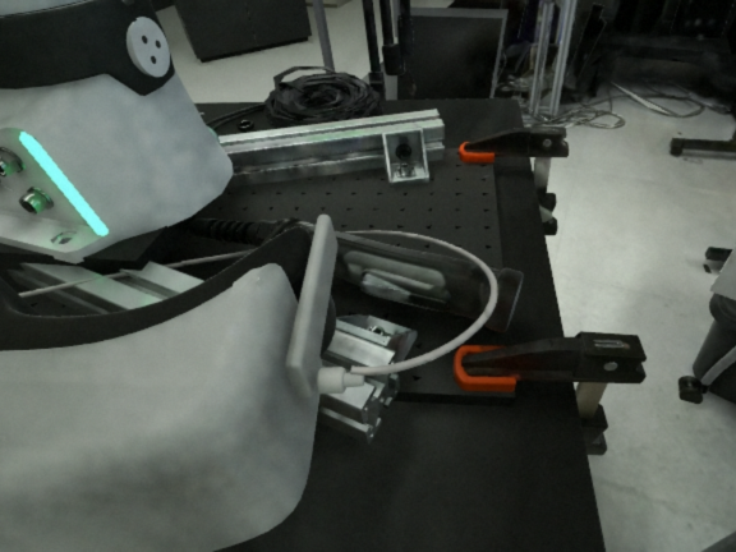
Between the point at (x=432, y=102) and the point at (x=51, y=99), what's the distance (centimeters)? Round it. Format: JSON

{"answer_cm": 43}

Between the point at (x=569, y=376) and the point at (x=133, y=243), what's the distance (centimeters)? Round it. Format: JSON

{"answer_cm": 31}

Between the point at (x=185, y=357) and the point at (x=647, y=362), what's the distance (centimeters)? Round it. Format: JSON

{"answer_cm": 124}

Depth estimate for the point at (x=185, y=357), please. (Unit: centimeters) Round it. Format: JSON

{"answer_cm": 15}

does the point at (x=647, y=362) sit further than 65 cm away from the lens
Format: JSON

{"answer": true}

Guess how far the point at (x=569, y=376) is from the lens. (Unit: centimeters) Round it. Format: JSON

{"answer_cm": 25}

The point at (x=133, y=243) is how far from the camera (centimeters)? Round it. Format: JSON

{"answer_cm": 33}

Would you say the point at (x=432, y=102) sits under 30 cm away from the camera? Format: JSON

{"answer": false}

